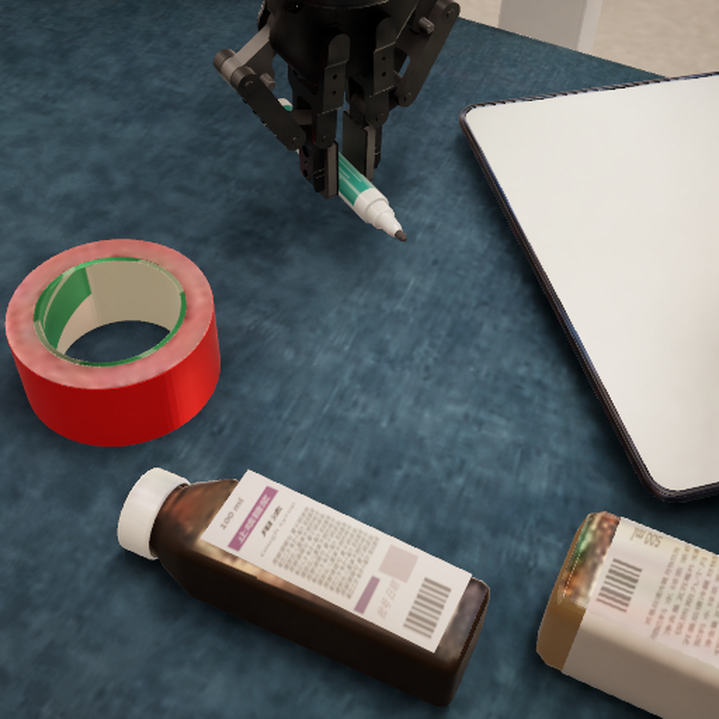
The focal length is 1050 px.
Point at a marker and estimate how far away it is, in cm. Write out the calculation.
Pixel: (360, 202)
Endpoints: (355, 213), (377, 191)
Span in the image = √((377 − 355)² + (213 − 191)²) = 31 px
Actual span ≈ 1.7 cm
Distance = focal length × actual span / span in the image = 1050 × 1.7 / 31 = 57.6 cm
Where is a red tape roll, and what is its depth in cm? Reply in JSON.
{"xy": [108, 402], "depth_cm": 49.5}
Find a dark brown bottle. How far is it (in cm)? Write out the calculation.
Pixel: (357, 596)
Endpoints: (161, 506), (474, 647)
Span in the image = √((474 − 161)² + (647 − 506)²) = 343 px
Actual span ≈ 14.5 cm
Distance = focal length × actual span / span in the image = 1050 × 14.5 / 343 = 44.4 cm
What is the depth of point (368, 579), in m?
0.428
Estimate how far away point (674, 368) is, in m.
0.535
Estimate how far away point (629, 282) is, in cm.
57.4
